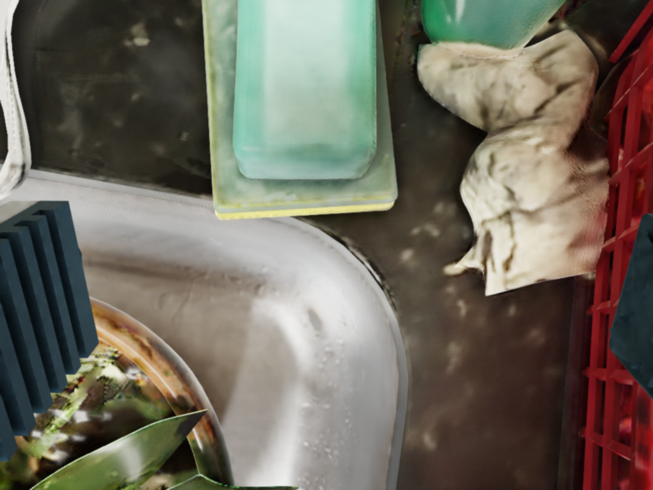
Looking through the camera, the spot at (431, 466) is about 23 centimetres away.
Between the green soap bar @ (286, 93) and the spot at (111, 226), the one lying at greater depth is the spot at (111, 226).
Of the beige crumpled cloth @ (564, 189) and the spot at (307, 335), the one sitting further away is the spot at (307, 335).
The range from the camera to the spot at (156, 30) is 24 centimetres.
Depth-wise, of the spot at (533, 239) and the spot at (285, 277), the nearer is the spot at (533, 239).
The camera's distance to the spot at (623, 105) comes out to 23 centimetres.
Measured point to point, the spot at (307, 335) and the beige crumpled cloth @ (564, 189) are 20 centimetres apart.
